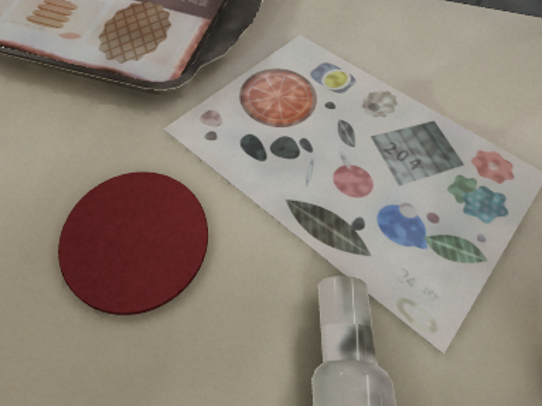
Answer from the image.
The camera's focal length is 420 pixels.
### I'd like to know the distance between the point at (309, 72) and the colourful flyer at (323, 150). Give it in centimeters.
7.4

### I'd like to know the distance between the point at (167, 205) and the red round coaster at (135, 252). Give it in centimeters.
3.5

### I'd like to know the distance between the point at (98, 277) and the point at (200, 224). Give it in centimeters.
6.7

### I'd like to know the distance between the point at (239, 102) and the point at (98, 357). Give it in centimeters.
19.0

